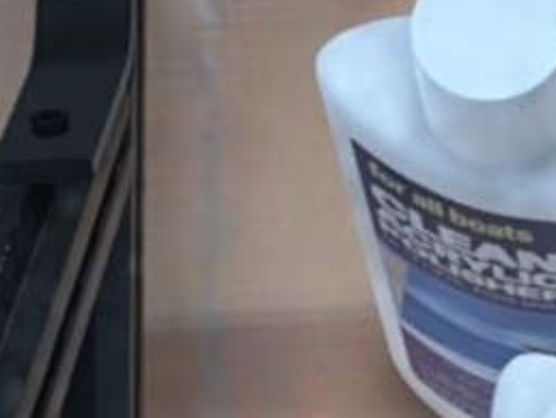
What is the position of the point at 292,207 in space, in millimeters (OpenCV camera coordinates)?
(3, 0, 790)

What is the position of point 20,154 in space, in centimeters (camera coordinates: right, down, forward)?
(-5.0, -1.1, 73.0)

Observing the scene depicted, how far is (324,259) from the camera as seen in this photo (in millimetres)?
785

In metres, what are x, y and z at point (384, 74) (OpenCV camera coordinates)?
(0.018, -0.023, 0.633)

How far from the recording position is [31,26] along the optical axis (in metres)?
0.81

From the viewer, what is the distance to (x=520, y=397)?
611 millimetres

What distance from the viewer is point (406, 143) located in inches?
24.78

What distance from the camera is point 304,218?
0.79 meters

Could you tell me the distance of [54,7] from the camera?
2.579 feet

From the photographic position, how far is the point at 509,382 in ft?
2.01

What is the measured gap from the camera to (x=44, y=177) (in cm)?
72.8

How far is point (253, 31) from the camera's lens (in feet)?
2.65
